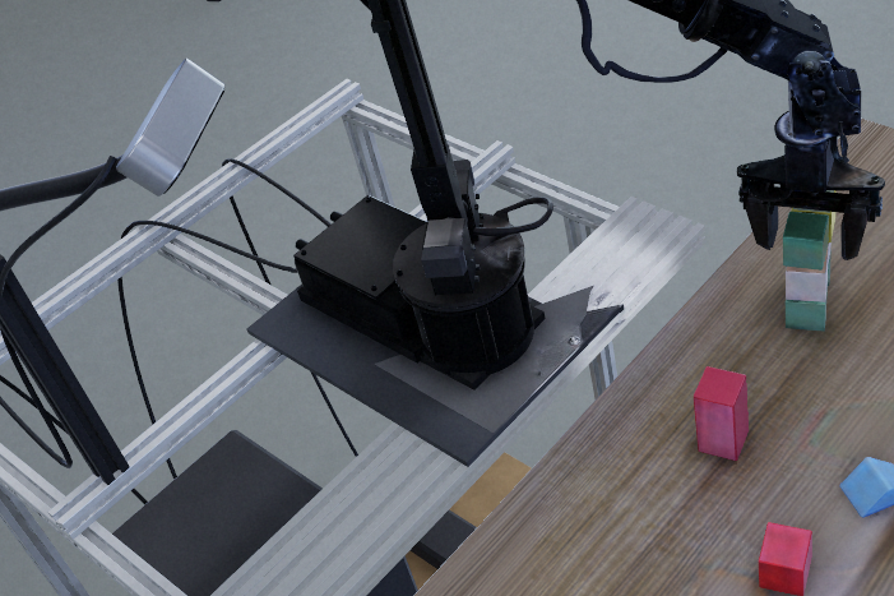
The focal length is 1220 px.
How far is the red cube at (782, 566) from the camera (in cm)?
76.2
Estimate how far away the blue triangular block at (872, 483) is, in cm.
78.9
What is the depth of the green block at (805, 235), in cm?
90.4
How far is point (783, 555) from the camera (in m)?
0.756
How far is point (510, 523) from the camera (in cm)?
83.4
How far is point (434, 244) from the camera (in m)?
0.837
